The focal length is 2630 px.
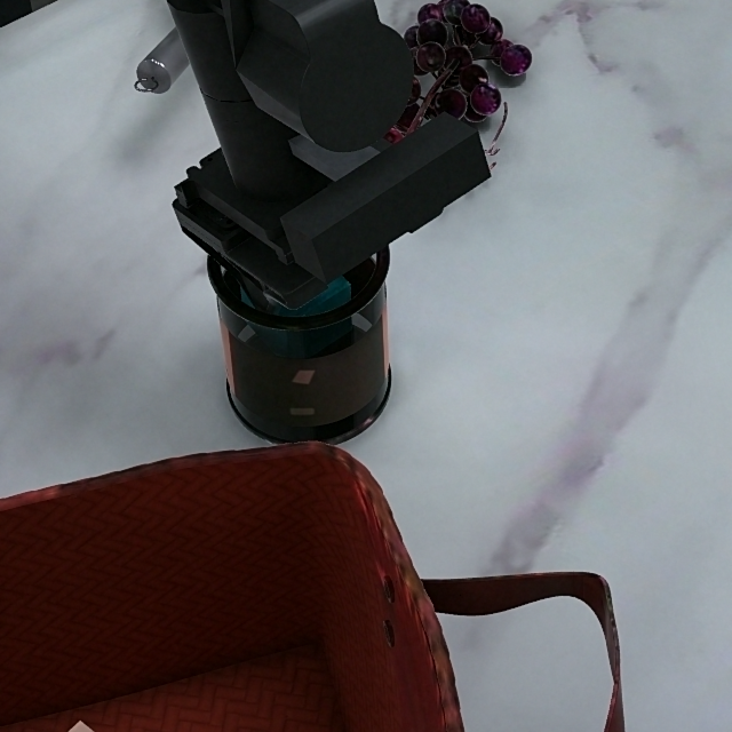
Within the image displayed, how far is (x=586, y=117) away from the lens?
4.832 feet

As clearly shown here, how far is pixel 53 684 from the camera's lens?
3.978 feet

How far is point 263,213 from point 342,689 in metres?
0.224

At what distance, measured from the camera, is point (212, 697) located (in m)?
1.233

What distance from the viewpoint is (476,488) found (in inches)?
51.69

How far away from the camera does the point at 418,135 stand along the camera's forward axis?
1.140 meters

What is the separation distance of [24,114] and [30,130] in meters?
0.013

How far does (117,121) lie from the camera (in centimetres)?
148.6

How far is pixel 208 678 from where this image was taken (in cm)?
123.9

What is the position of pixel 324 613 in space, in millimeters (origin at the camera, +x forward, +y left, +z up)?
(1218, 19, -115)

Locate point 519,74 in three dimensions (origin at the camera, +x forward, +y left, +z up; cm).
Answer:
(149.6, -8.7, 16.5)

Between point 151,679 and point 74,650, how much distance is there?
0.051 metres

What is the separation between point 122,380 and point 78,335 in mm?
40

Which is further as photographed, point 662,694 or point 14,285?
point 14,285

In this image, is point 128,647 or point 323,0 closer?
point 323,0

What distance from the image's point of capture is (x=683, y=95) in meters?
1.480

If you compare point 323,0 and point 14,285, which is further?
point 14,285

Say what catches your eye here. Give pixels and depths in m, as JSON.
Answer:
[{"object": "silver metal scoop", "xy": [162, 71], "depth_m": 1.399}]
